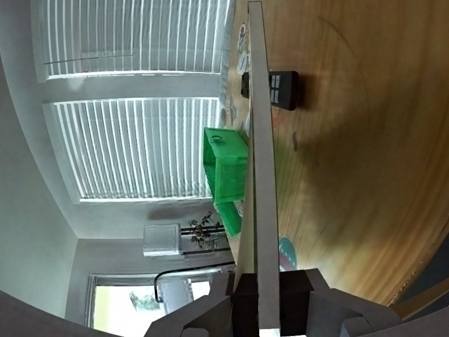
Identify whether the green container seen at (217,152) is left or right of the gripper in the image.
left
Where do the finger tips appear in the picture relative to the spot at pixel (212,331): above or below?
above
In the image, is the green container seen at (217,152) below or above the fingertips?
above
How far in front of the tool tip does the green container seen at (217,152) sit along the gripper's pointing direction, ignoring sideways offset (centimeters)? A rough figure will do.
27
